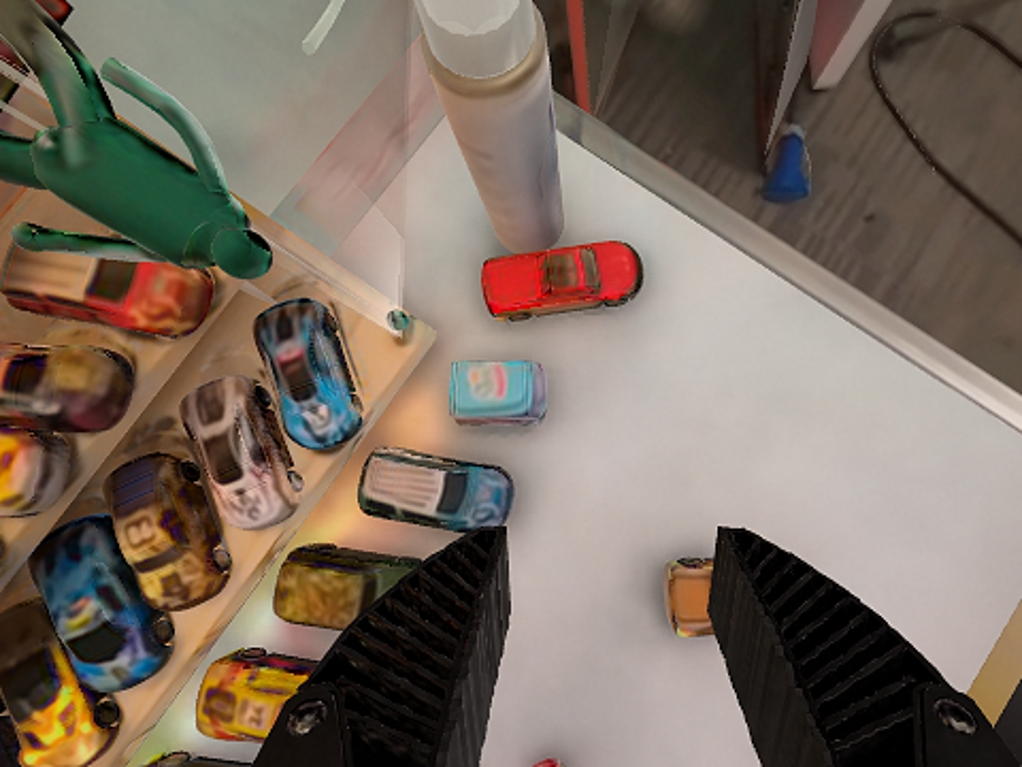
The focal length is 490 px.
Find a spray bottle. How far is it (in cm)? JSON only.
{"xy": [477, 116], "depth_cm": 14.0}
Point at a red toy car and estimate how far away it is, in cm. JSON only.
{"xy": [539, 290], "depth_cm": 21.9}
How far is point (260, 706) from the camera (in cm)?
19.5
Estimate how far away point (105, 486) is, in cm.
20.0
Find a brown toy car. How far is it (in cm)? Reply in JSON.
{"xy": [186, 535], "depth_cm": 19.7}
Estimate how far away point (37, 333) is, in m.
0.22
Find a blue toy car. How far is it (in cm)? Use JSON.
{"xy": [130, 638], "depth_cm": 19.3}
